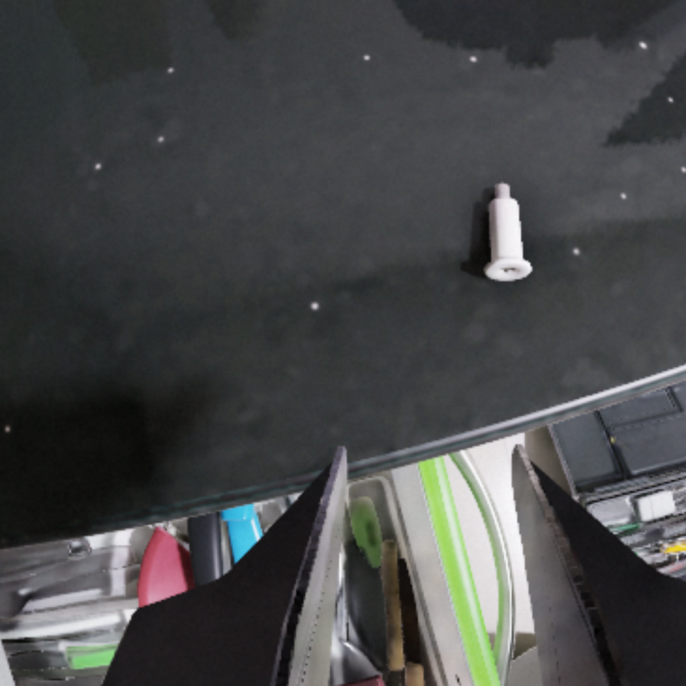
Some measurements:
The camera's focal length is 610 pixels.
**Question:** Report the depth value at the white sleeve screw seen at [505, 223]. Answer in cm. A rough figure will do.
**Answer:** 14 cm

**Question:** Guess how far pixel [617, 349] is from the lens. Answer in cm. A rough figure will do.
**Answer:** 14 cm

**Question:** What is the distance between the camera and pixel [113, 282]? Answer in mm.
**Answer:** 140 mm

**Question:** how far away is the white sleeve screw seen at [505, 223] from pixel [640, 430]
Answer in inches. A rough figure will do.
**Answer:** 36 in

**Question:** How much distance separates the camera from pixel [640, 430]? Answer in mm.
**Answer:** 922 mm

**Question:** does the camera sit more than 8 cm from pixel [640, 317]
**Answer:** yes

